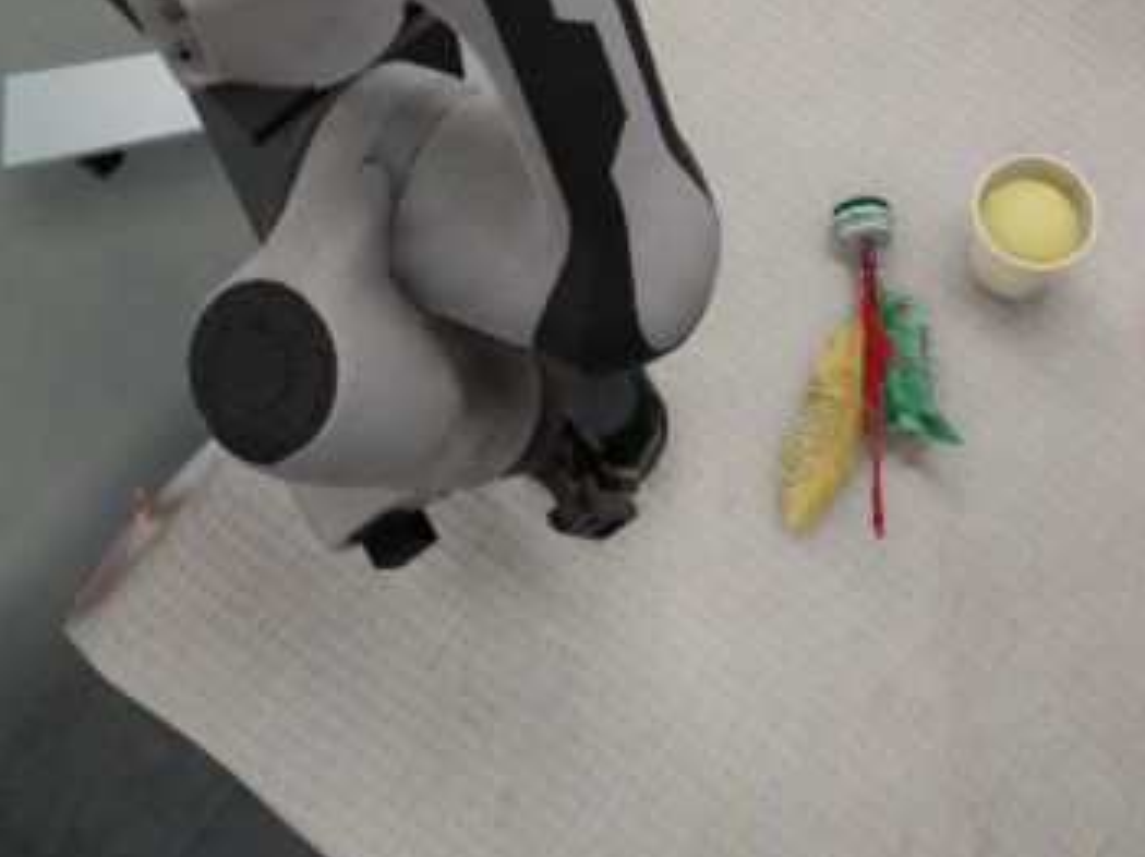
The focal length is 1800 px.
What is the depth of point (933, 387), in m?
1.038
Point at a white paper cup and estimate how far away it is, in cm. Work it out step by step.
Location: (1045, 171)
Opposite edges: (1035, 153), (1035, 290)
Apparent span = 290 - 153 = 137 px
True span: about 8.1 cm
Depth = focal length * true span / apparent span = 1800 * 8.1 / 137 = 106.4 cm
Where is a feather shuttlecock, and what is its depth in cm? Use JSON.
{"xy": [862, 227], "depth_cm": 106.8}
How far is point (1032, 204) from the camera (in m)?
1.035
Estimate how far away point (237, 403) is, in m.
0.696
